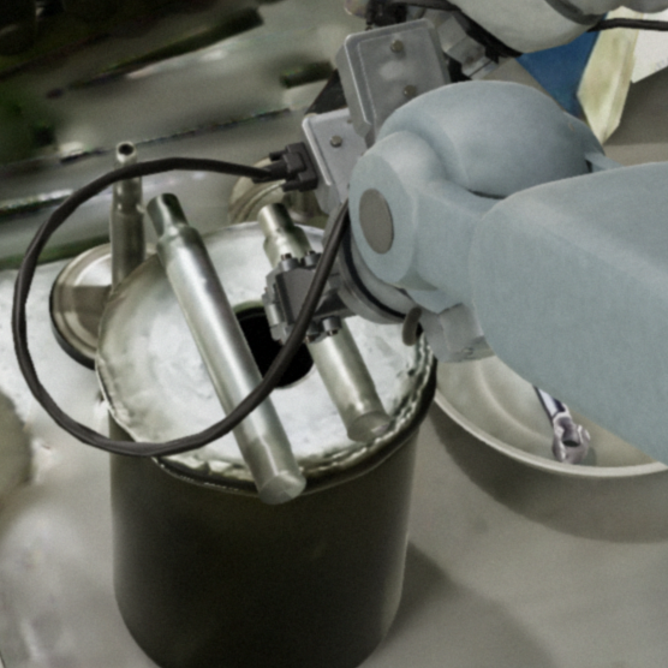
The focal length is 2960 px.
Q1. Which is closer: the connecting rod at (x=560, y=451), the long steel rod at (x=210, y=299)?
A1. the long steel rod

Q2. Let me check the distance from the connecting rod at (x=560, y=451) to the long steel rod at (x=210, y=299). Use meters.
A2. 0.31m

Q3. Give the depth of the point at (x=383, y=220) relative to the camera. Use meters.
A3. 1.16m

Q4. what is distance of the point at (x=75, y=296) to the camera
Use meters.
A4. 1.76m

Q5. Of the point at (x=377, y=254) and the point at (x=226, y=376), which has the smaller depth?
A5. the point at (x=377, y=254)

